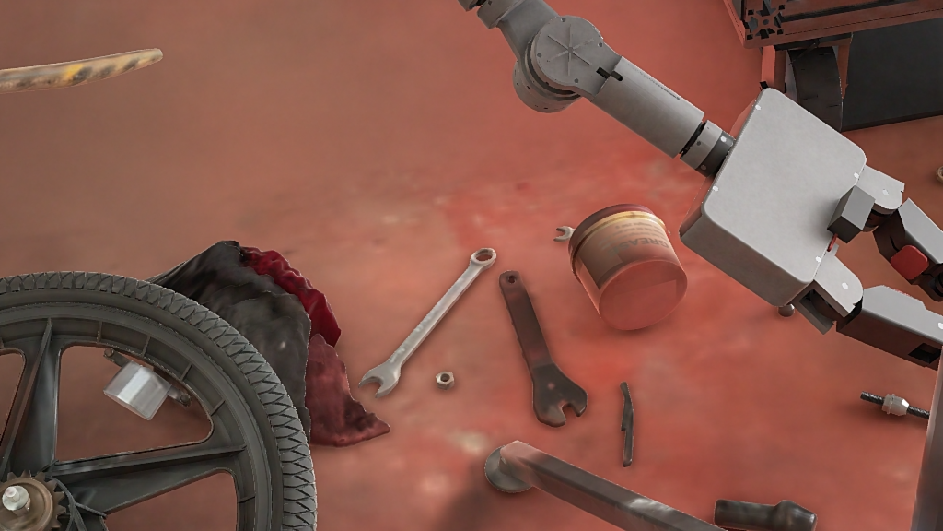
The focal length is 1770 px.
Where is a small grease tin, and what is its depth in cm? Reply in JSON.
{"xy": [646, 265], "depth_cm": 169.4}
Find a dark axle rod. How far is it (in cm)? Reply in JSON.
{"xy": [902, 407], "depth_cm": 165.4}
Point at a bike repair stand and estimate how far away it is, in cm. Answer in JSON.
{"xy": [586, 490], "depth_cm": 147.3}
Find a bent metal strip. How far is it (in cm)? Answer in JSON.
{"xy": [627, 462], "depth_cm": 164.8}
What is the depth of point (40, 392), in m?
1.61
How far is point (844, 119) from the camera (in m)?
1.94
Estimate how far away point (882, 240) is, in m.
1.58
